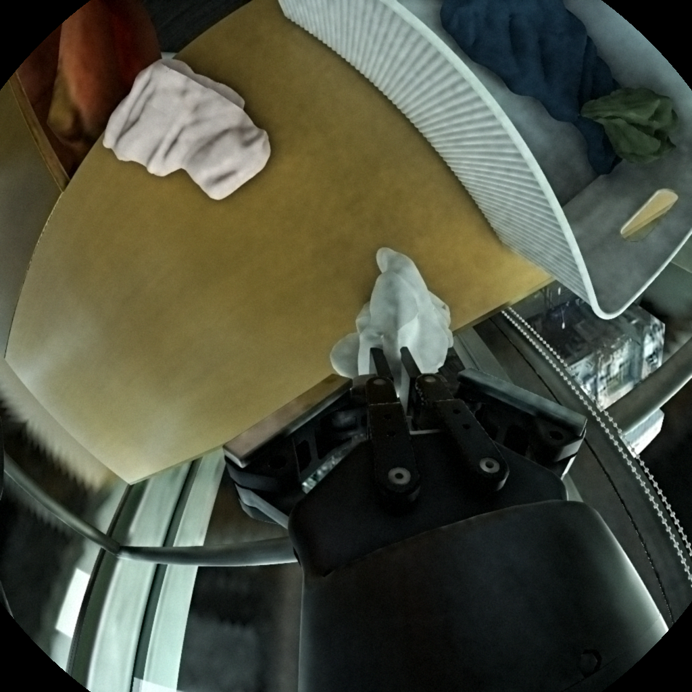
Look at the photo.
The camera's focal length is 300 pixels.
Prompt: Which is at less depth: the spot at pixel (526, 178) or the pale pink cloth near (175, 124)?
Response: spot at pixel (526, 178)

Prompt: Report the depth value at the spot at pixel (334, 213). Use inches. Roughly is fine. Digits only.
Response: 11

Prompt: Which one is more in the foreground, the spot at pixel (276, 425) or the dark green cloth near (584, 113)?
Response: spot at pixel (276, 425)

